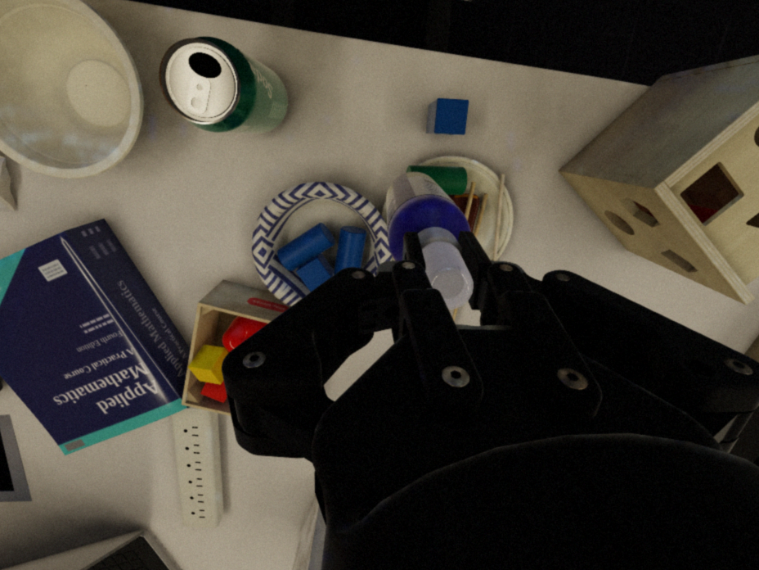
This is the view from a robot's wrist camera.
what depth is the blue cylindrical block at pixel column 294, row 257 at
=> The distance from the camera to the blue cylindrical block at pixel column 294, row 257 is 37.1 centimetres.
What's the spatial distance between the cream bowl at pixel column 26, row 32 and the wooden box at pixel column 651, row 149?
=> The real-world distance between the cream bowl at pixel column 26, row 32 and the wooden box at pixel column 651, row 149 is approximately 55.4 centimetres.
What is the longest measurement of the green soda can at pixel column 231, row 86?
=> The actual length of the green soda can at pixel column 231, row 86 is close to 11.2 centimetres.
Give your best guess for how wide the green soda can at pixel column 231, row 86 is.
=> The estimated width of the green soda can at pixel column 231, row 86 is 6.4 centimetres.
